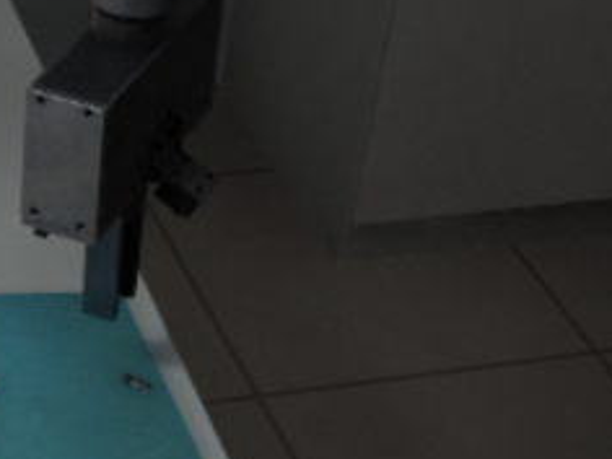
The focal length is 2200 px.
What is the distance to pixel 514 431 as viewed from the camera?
2560 mm

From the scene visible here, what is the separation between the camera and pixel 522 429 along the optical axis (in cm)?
256.7

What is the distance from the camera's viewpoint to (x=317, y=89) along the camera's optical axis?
279.5cm

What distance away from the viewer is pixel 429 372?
8.630 ft

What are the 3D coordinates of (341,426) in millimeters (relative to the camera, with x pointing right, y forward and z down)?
(40, 2519, 225)

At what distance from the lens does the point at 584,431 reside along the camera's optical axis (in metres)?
2.581

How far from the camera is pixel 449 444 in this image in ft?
8.275

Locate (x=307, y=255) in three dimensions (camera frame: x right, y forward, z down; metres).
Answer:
(0.002, 2.795, 0.033)

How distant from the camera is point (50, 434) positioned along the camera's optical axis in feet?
4.168

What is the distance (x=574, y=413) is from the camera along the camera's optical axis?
2606 millimetres

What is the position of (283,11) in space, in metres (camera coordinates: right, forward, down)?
(-0.029, 2.871, -0.281)

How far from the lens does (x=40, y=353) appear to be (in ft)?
4.368

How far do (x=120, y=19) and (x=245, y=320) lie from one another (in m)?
1.497
